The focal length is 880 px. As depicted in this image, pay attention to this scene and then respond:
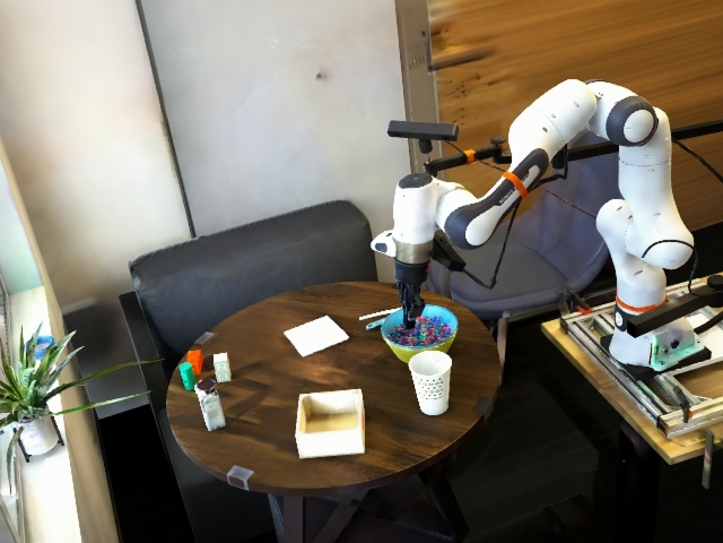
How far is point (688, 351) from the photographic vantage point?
7.122 ft

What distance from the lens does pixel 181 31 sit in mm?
3056

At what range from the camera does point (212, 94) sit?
319.8 centimetres

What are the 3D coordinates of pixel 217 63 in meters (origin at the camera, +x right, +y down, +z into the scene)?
(-0.521, -0.749, 3.155)

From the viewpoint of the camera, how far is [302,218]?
3364 millimetres

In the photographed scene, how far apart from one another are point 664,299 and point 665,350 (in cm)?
12.8

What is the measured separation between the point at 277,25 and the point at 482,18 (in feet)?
2.78

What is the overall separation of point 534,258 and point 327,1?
4.221 ft

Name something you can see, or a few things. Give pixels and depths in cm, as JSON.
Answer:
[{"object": "yellow green bowl", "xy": [403, 354], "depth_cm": 195.9}, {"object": "white napkin", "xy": [329, 335], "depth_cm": 213.1}, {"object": "white cup", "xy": [433, 379], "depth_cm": 177.4}, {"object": "green plant", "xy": [35, 429], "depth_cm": 210.8}, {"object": "cream wooden box", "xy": [343, 411], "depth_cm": 186.3}, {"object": "glass spice jar", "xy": [212, 408], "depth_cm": 185.0}]

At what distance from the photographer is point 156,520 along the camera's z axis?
310.6 centimetres

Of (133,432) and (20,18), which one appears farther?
(133,432)

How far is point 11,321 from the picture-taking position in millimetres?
2753

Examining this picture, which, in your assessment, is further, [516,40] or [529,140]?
[516,40]

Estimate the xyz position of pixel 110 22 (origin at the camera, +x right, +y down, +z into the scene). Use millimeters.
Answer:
(-856, -849, 2966)

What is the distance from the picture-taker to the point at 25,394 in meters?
2.06

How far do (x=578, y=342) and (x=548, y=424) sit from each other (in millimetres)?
1051

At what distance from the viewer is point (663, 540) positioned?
2.80m

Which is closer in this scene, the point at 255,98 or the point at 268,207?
the point at 255,98
